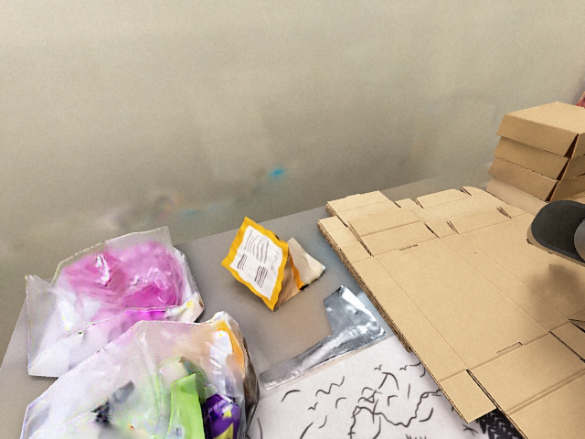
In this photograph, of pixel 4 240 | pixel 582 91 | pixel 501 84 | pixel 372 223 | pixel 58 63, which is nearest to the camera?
pixel 372 223

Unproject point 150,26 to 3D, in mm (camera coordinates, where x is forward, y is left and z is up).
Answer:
(569, 282, 383)

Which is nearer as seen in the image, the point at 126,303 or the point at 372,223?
the point at 126,303

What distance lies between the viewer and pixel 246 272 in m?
0.405

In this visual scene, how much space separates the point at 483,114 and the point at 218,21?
1040 millimetres

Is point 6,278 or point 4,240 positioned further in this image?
point 6,278

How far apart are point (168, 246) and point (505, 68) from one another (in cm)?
126.8

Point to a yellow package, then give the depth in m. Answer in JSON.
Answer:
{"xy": [270, 263], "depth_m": 0.404}

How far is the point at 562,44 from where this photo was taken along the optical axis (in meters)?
1.089

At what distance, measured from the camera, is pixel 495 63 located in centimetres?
100.3

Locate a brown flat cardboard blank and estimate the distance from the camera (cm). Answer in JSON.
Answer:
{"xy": [452, 280], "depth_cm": 39.8}

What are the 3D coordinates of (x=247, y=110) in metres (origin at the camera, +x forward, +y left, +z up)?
(0.738, 0.116, 0.281)

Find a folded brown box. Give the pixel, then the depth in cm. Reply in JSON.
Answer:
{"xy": [535, 155], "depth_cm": 53.1}

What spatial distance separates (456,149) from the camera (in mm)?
1176

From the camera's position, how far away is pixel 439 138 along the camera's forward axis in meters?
1.096

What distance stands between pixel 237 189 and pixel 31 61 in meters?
0.498

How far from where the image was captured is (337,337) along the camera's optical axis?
360mm

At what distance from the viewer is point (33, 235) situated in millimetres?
694

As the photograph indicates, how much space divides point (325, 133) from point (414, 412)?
74.2 cm

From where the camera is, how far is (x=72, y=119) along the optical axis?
600mm

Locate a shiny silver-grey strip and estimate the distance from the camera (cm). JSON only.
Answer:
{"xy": [350, 317], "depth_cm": 38.2}
